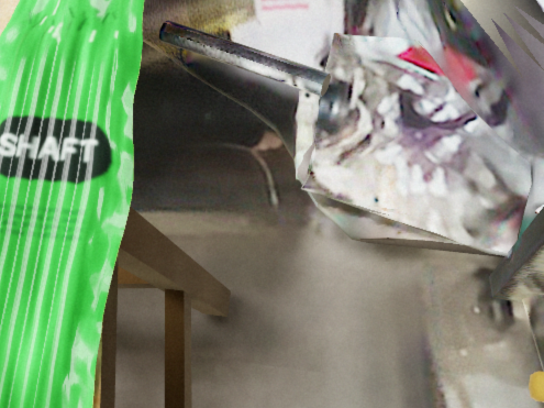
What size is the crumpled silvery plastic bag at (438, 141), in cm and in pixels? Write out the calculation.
Actual span ≈ 22.4 cm
Endpoints: (319, 101), (530, 173)
Apparent span = √((530 - 319)² + (173 - 101)²) = 223 px
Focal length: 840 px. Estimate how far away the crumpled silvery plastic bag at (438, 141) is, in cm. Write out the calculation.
Depth = focal length × actual span / apparent span = 840 × 22.4 / 223 = 84.4 cm
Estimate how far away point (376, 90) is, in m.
0.902
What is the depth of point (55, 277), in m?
0.295
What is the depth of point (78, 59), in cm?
32.3
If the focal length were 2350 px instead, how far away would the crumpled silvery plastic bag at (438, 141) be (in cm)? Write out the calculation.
Depth = focal length × actual span / apparent span = 2350 × 22.4 / 223 = 236.1 cm
